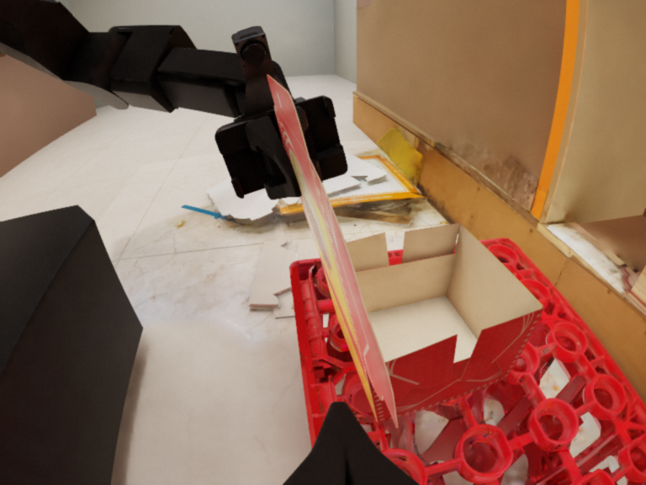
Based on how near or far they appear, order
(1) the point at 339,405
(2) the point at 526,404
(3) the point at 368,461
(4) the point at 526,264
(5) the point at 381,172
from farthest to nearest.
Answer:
(5) the point at 381,172 → (4) the point at 526,264 → (2) the point at 526,404 → (1) the point at 339,405 → (3) the point at 368,461

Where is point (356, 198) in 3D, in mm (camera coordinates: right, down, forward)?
(86, -114, 857)

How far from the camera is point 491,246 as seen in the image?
0.38 metres

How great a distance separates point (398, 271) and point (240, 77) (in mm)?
257

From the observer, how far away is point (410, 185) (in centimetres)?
93.8

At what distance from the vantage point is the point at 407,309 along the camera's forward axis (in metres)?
0.29

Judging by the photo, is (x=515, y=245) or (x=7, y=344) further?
(x=515, y=245)

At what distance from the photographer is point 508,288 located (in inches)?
8.27

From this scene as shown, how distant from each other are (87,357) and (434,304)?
1.271 feet

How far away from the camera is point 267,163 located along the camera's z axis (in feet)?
0.84

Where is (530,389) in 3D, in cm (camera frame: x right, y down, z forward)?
(16.9, 12.0, 22.0)

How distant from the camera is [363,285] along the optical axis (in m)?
0.27

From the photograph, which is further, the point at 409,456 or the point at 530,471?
the point at 530,471

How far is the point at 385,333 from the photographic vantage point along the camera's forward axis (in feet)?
0.89

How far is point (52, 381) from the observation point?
0.24 meters

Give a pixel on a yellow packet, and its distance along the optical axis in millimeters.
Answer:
(412, 157), 993 millimeters

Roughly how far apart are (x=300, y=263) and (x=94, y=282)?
268 mm

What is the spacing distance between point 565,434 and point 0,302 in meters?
0.54
